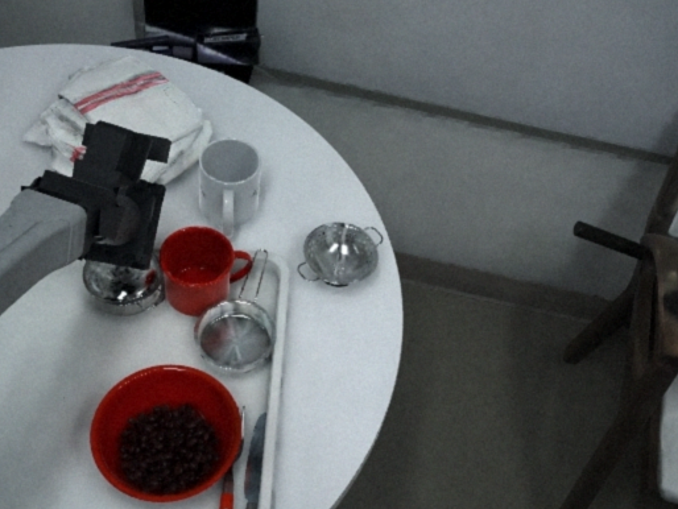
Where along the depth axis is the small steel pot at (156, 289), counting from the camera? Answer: ~3.7 feet.
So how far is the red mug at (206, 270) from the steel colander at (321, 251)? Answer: ~0.5 feet.
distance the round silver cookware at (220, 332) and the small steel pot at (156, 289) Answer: ~0.3 feet.
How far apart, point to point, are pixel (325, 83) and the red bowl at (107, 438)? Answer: ~2.9 feet.
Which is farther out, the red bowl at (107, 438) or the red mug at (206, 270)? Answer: The red mug.
